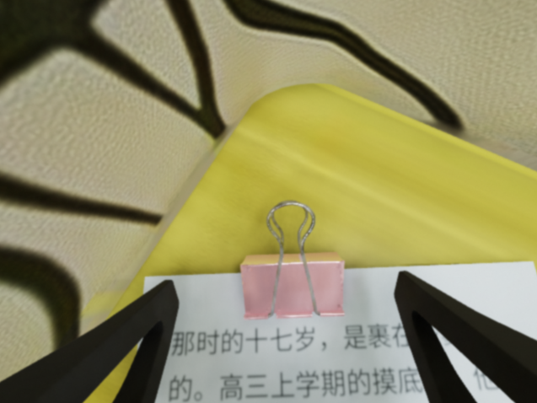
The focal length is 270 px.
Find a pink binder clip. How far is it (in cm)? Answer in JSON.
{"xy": [264, 293], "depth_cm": 13.0}
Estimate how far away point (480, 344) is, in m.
0.06
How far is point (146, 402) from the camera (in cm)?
8.4
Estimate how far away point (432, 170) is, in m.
0.16
